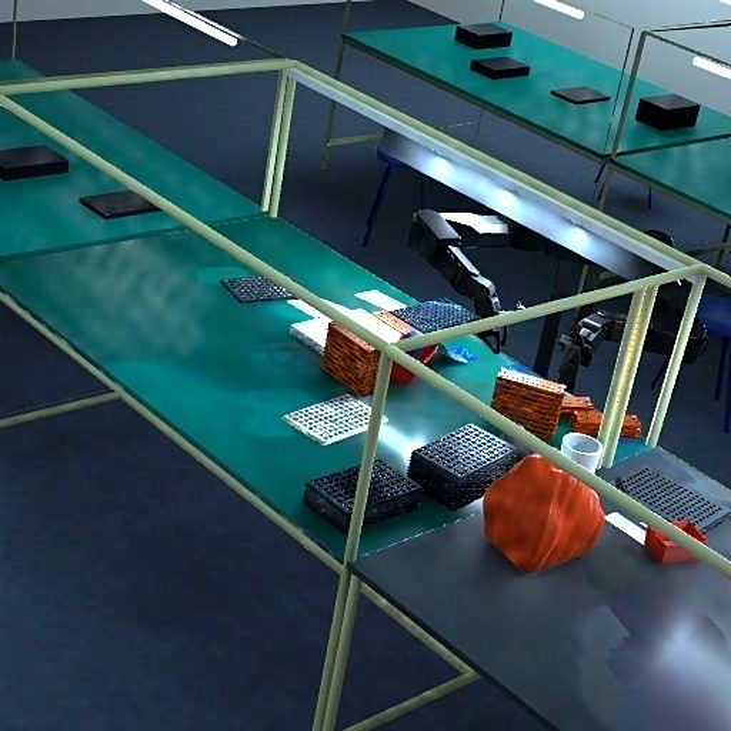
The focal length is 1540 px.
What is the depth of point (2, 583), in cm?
464.8
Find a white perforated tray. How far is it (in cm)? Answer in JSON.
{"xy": [330, 420], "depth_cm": 429.2}
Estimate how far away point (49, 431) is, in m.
5.463
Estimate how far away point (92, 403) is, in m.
5.384
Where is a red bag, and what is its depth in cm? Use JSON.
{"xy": [540, 528], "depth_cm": 369.7}
